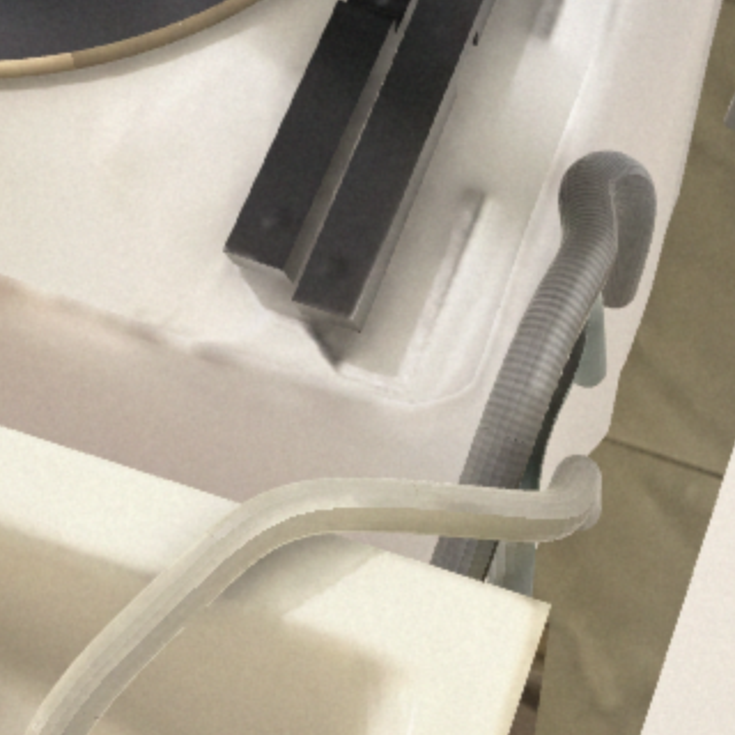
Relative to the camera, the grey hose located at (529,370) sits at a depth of 90.0 centimeters.
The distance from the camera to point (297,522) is 80.8 centimeters.
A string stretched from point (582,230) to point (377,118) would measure 10.0 centimeters.
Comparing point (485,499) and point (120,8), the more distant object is point (120,8).
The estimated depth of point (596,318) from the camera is 104.0 centimeters.
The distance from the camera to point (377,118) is 96.1 centimeters.
